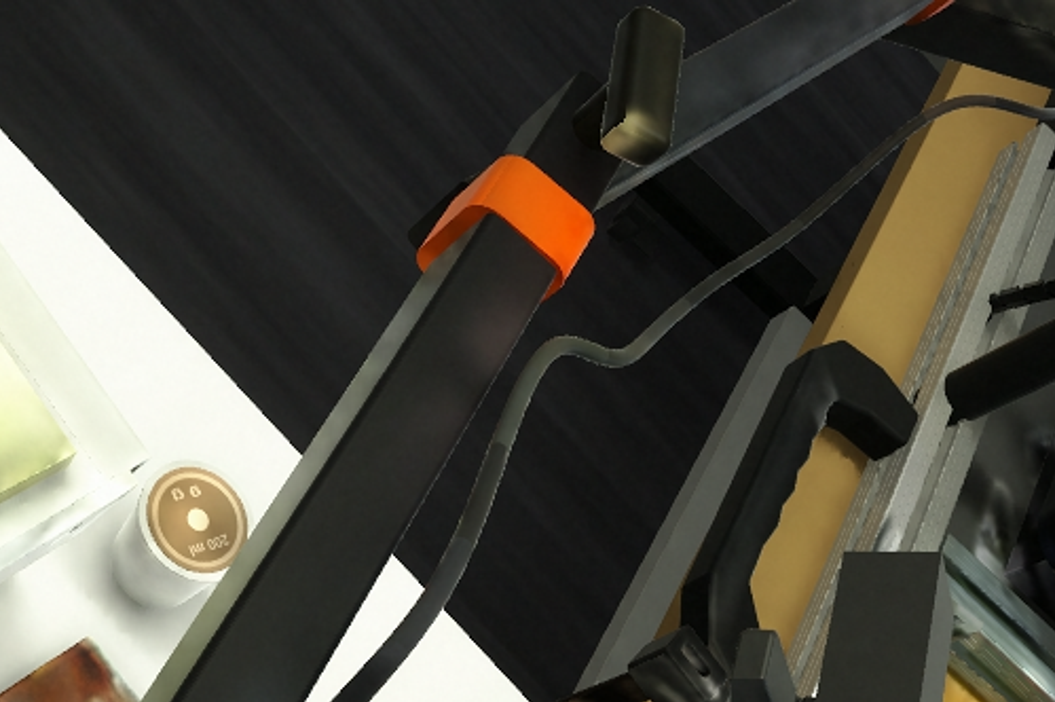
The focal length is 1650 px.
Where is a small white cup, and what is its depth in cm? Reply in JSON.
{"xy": [170, 514], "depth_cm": 60.4}
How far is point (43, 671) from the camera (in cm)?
59.1
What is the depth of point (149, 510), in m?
0.60
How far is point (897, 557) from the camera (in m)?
0.43
